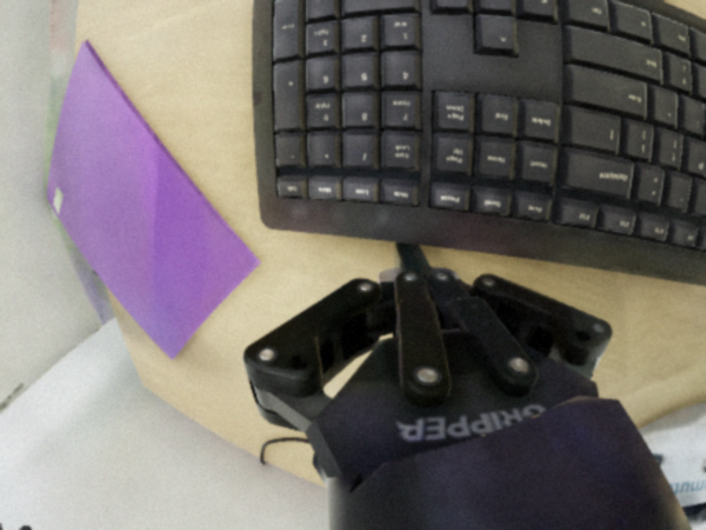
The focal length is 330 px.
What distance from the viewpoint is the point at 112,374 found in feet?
1.61

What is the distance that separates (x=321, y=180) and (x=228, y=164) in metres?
0.09

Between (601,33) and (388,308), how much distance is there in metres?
0.15

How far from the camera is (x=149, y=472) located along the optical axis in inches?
14.40

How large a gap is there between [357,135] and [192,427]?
0.52m

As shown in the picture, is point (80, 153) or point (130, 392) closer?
point (80, 153)

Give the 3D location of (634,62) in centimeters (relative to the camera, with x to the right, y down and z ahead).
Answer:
(12.2, -8.7, 8.6)

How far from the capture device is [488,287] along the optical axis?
119 millimetres

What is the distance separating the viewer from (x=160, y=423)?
44.4 centimetres

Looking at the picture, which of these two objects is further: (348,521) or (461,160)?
(461,160)

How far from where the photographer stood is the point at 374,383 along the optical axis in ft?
0.27

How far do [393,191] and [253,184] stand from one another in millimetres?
106

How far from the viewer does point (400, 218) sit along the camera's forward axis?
157mm

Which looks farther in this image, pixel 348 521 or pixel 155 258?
pixel 155 258

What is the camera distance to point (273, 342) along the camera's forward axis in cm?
9.3

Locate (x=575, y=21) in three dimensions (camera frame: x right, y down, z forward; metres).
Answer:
(0.095, -0.104, 0.091)

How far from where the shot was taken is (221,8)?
0.509ft
